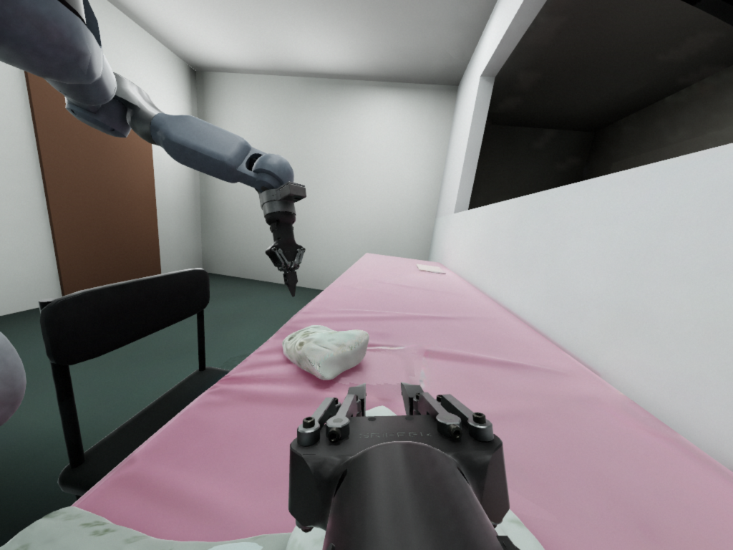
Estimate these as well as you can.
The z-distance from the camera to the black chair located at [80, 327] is 47.8cm.
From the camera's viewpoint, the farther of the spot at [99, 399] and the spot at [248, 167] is the spot at [99, 399].
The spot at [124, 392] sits 122.9cm from the camera.
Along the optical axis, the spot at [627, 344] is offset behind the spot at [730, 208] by 12.5cm.
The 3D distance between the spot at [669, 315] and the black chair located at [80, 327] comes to 117.3cm.
